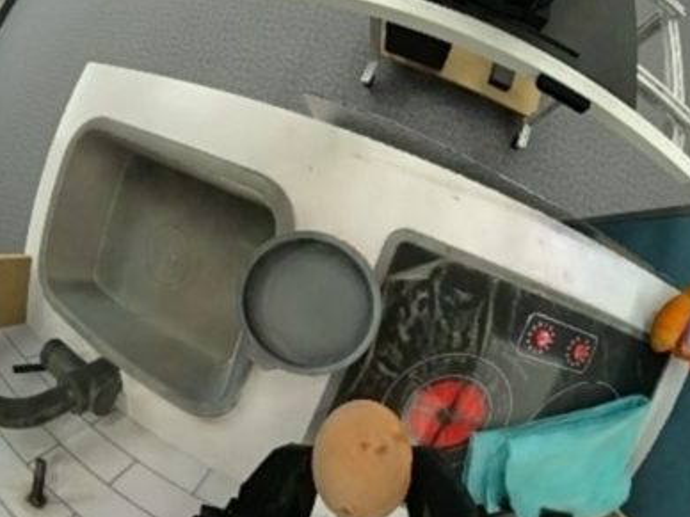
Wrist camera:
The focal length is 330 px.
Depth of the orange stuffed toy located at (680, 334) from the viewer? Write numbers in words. One hundred fifty-three millimetres.
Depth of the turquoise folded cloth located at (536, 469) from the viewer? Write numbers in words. One hundred seventy-two millimetres.
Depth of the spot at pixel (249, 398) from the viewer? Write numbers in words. Two hundred eight millimetres.
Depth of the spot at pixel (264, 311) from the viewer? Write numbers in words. One hundred forty-eight millimetres.
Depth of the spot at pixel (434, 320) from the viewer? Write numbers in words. One hundred ninety-one millimetres.
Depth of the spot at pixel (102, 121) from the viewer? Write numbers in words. Two hundred five millimetres.
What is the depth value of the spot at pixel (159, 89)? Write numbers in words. Two hundred four millimetres.
